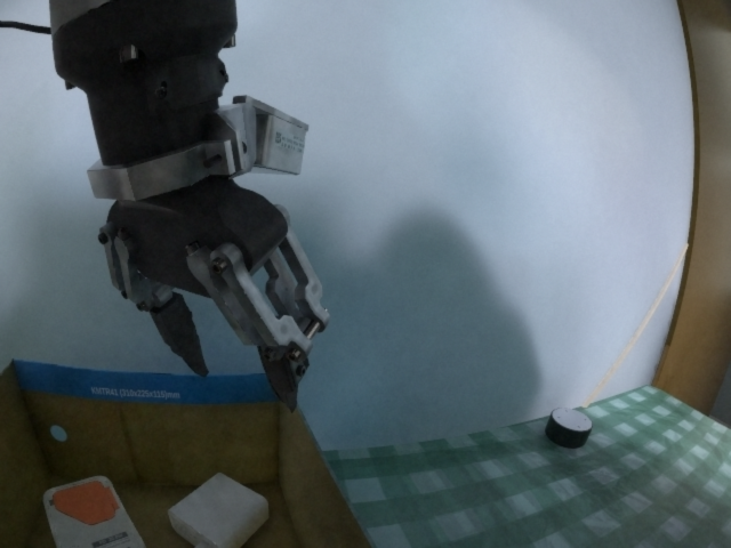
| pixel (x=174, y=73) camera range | 8.2cm |
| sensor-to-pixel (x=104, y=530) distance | 14.0cm |
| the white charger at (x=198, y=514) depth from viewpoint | 18.4cm |
